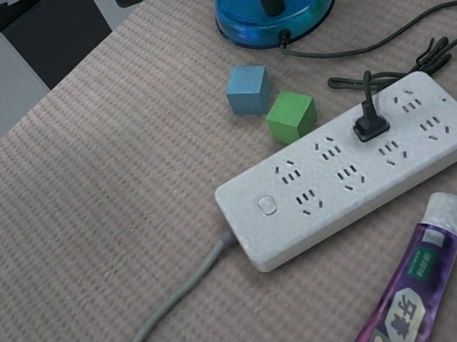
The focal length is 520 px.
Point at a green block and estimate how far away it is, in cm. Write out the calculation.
Location: (302, 117)
Edges: (279, 141), (304, 95)
Size in the image = √((304 - 279)² + (141 - 95)²) = 52 px
True size ≈ 5.1 cm
Depth = focal length · true size / size in the image = 520 · 5.1 / 52 = 51.0 cm
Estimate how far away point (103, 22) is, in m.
0.826
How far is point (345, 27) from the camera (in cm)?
56.1
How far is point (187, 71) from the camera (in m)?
0.597
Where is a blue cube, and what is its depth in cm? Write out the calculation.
Location: (242, 84)
Edges: (248, 66), (248, 114)
Size in the image = 114 - 66 = 48 px
True size ≈ 4.9 cm
Depth = focal length · true size / size in the image = 520 · 4.9 / 48 = 53.1 cm
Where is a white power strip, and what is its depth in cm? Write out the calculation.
Location: (305, 192)
Edges: (318, 127), (368, 212)
Size in the image = √((368 - 318)² + (212 - 127)²) = 99 px
True size ≈ 9.2 cm
Depth = focal length · true size / size in the image = 520 · 9.2 / 99 = 48.3 cm
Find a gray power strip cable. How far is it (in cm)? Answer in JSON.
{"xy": [154, 316], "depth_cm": 45.8}
